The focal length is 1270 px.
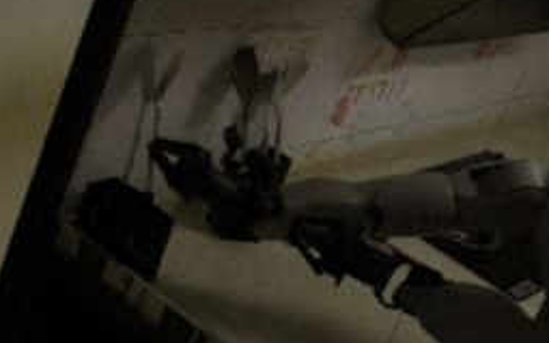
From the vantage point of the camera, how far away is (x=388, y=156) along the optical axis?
10.163ft

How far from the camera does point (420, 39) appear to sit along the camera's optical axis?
104.35 inches

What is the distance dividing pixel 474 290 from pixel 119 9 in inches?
26.66

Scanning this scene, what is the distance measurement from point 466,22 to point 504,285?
0.554m

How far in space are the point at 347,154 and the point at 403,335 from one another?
663 millimetres

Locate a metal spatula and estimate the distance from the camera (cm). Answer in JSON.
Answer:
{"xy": [244, 70], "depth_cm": 226.6}

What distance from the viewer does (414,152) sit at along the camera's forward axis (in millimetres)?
3219

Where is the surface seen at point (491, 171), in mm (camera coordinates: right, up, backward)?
(356, 0, -2131)

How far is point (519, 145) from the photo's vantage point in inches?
141.62

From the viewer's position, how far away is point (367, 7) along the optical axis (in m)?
2.610

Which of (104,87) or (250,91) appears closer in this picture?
(104,87)

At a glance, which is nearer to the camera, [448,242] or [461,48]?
[448,242]

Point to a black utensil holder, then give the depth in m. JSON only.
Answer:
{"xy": [162, 236], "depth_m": 2.082}

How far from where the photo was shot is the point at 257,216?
81.44 inches

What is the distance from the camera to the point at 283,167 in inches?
98.03

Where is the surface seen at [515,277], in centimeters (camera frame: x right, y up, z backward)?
(50.7, -22.2, -274.6)

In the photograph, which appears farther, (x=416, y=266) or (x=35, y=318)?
(x=35, y=318)

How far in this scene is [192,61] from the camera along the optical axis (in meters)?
2.186

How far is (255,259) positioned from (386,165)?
78.3cm
